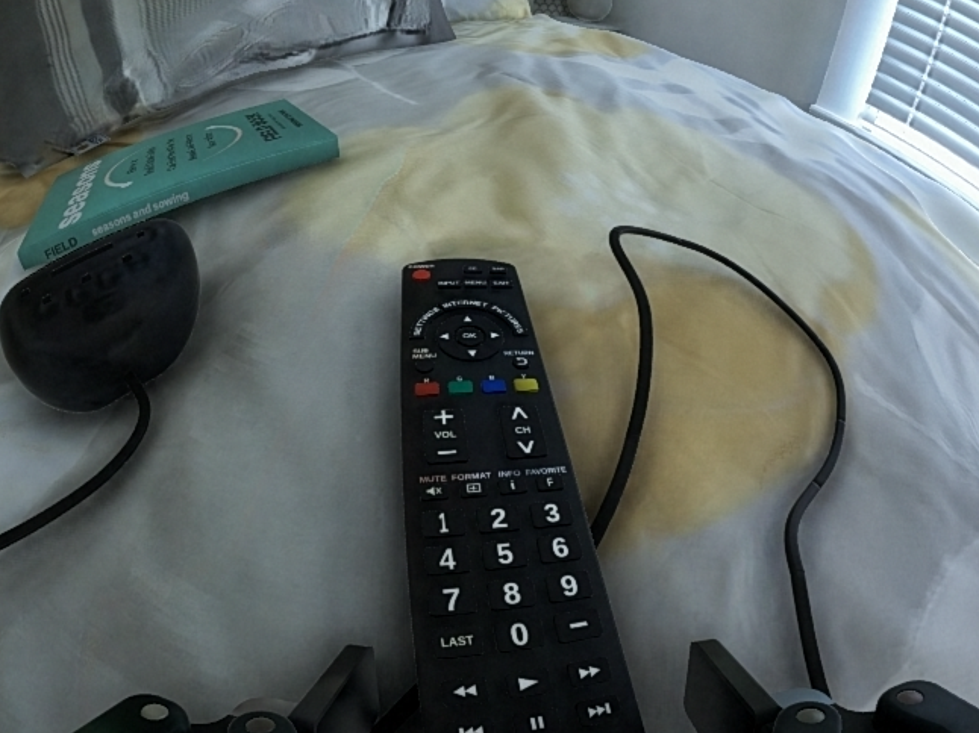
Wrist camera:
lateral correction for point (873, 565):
right
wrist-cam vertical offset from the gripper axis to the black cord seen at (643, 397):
up: 7.3 cm
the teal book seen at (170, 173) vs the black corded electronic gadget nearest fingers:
the black corded electronic gadget
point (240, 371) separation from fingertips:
14.4 cm
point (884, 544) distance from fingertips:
14.8 cm
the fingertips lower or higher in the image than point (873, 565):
lower
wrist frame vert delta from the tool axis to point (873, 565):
up: 0.3 cm
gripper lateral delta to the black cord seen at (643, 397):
right: 4.1 cm
